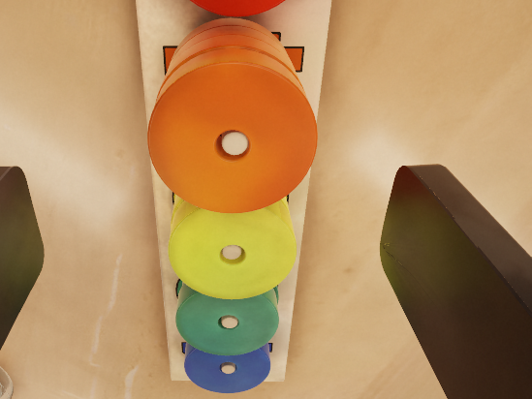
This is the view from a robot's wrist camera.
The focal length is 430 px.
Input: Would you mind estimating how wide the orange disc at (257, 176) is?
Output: 1.4 in
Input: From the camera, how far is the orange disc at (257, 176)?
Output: 3.8 in
